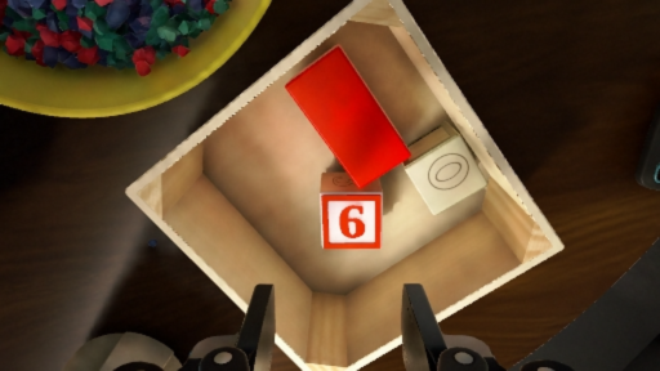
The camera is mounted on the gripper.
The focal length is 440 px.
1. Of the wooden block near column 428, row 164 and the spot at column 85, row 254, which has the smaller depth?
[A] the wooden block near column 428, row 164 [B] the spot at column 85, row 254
A
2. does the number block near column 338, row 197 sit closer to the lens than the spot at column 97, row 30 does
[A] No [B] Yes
A
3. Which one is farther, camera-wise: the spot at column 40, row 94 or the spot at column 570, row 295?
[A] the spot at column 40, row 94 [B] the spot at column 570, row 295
B
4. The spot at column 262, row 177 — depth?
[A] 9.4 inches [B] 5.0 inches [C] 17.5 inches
A
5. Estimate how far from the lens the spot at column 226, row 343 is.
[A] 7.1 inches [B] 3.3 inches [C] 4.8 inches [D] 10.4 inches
C
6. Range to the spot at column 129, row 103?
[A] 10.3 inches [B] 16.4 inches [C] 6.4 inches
C
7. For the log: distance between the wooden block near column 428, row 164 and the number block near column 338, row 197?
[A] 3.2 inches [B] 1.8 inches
B
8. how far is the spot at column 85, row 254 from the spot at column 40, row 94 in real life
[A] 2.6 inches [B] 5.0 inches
B
